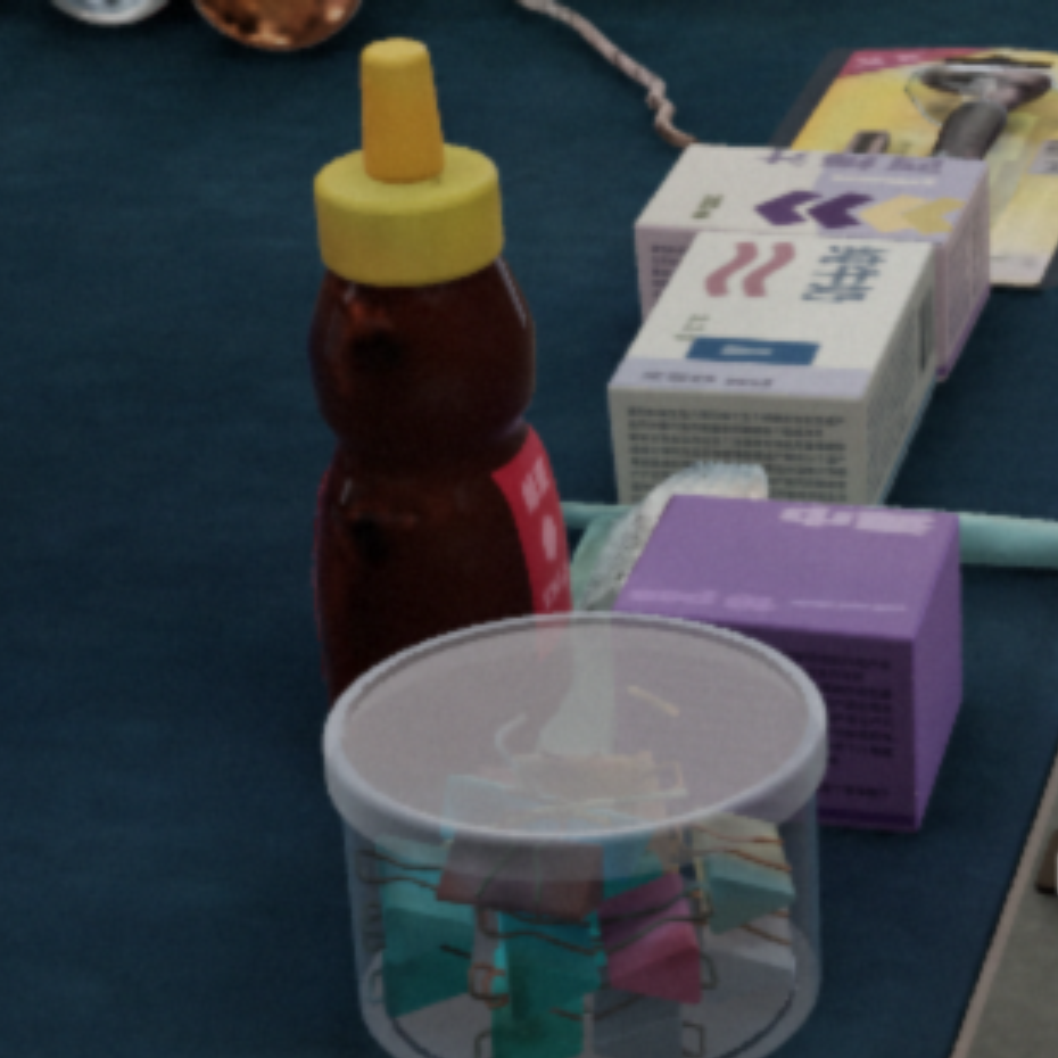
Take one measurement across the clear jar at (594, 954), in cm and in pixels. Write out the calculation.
Actual size: about 9.4 cm
Edges: (355, 966), (819, 943)
Apparent size = sqrt((819 - 355)^2 + (966 - 943)^2) = 465 px
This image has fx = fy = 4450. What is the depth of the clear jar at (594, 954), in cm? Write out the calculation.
Depth = focal length * actual size / apparent size = 4450 * 9.4 / 465 = 90.0 cm
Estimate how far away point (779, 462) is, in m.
1.103
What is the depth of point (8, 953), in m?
0.949
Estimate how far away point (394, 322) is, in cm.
95.6
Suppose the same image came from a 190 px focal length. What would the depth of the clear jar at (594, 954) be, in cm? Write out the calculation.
Depth = focal length * actual size / apparent size = 190 * 9.4 / 465 = 3.8 cm
